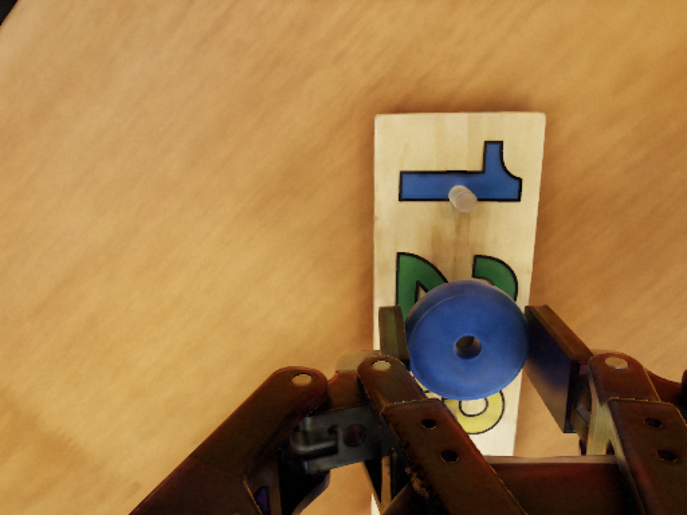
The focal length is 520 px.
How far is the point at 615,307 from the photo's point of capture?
0.19 metres

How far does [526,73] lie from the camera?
6.67 inches

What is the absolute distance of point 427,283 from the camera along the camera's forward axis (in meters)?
0.18

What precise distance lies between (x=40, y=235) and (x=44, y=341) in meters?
0.04

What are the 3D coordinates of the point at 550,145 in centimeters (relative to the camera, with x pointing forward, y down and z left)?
(17.6, -3.8, -7.0)

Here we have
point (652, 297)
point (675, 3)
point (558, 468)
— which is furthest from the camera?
point (652, 297)

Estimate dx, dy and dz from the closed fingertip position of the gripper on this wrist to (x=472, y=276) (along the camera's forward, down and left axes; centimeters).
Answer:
(1.0, -1.8, -0.6)

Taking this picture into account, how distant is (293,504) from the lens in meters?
0.11

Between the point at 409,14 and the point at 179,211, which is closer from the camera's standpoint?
the point at 409,14

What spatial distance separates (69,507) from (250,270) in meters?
0.14

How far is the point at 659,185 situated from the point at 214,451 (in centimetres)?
16.8

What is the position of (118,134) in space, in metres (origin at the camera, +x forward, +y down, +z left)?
(0.178, -0.042, 0.077)

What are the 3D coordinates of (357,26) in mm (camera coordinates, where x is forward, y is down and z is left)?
(166, -74, -4)

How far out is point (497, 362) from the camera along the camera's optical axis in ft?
0.52

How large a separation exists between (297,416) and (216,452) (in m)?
0.02

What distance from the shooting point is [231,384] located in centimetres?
20.6

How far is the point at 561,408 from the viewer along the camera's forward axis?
0.440 ft

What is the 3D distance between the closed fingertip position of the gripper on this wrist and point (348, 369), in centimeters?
5.2

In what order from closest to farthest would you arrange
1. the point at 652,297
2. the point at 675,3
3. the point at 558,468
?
1. the point at 558,468
2. the point at 675,3
3. the point at 652,297

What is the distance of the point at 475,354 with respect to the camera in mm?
158

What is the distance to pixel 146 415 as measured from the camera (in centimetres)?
21.1

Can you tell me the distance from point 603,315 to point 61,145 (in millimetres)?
204

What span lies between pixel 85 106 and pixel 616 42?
0.576ft

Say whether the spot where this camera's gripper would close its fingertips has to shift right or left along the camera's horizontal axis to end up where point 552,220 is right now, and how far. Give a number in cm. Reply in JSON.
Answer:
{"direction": "right", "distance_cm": 3.6}

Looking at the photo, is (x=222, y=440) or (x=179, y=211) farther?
(x=179, y=211)

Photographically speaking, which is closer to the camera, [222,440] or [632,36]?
[222,440]

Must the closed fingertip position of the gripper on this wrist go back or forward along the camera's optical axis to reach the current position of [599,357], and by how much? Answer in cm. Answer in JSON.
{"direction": "back", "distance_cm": 4.6}
